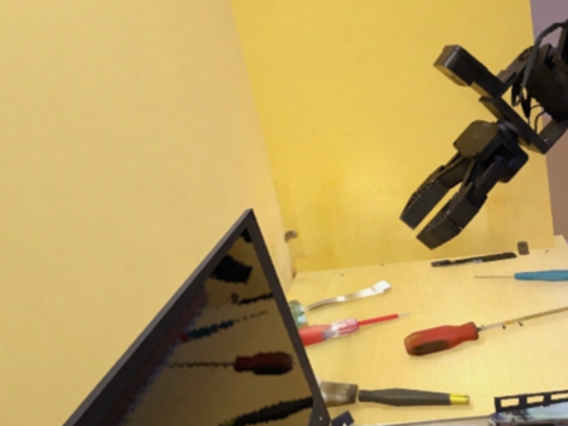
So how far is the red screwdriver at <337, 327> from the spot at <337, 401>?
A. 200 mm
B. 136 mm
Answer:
B.
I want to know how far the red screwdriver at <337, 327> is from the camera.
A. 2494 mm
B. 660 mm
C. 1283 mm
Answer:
B.
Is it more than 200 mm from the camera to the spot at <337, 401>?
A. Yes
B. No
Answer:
A.
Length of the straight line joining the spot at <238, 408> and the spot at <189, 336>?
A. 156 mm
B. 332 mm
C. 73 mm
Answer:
C.
